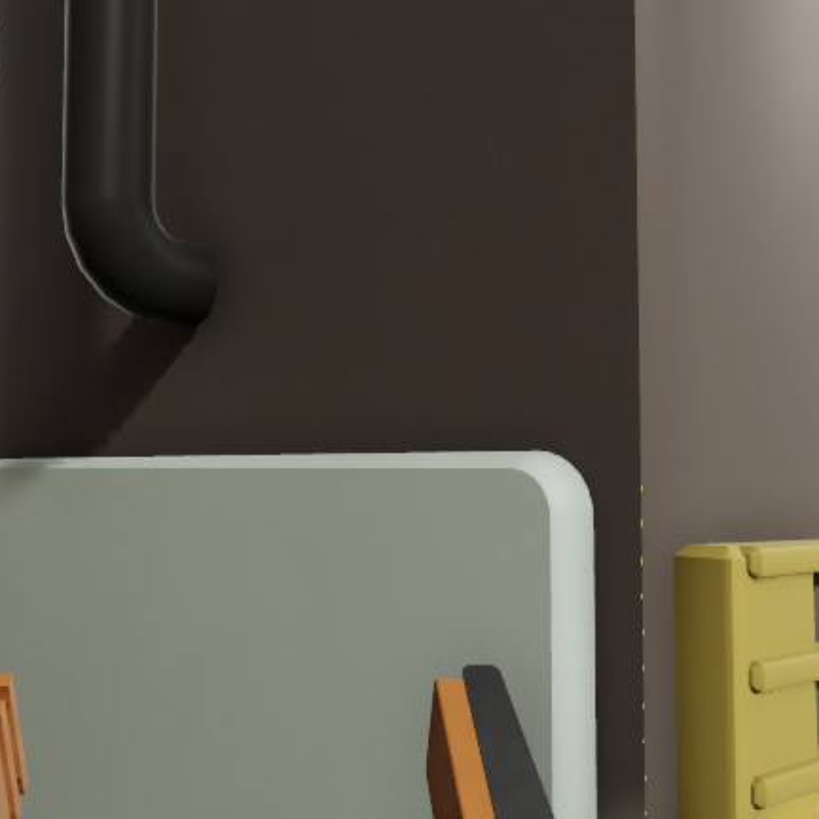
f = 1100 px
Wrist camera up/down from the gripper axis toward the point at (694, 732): Down
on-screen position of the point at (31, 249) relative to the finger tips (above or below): Above
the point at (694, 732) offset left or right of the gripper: Right by 2.3 inches
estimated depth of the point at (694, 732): 5.4 inches
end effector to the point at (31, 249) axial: 7.2 inches
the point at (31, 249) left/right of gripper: Left
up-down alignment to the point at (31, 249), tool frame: Down by 0.5 inches
